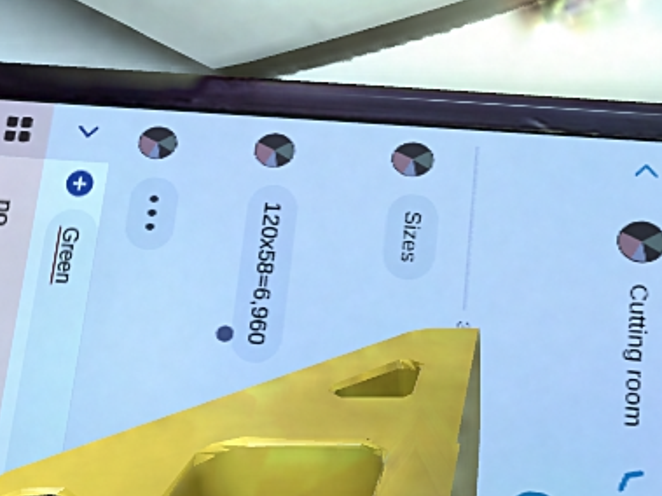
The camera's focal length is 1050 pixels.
How far away does the spot at pixel [652, 434] sit from the point where this was shot? Answer in a sentence. Answer: The depth is 13.0cm.
Determine the distance from the spot at pixel [334, 241] to the spot at pixel [296, 198]. Tell me briefly. Answer: Best guess: 0.8cm.
Please determine how far apart the spot at pixel [140, 161] and the spot at pixel [652, 434] are. Tell me briefly. Answer: About 7.7cm apart.
What's the depth of the spot at pixel [245, 357] in this frame? Tell me briefly. Answer: Close to 14.1cm.
What's the depth of the spot at pixel [334, 241] in this frame? Answer in a sentence. Answer: It's about 14.1cm away.
the depth at the spot at pixel [25, 306]? Tell me briefly. Answer: Looks like 14.7cm.
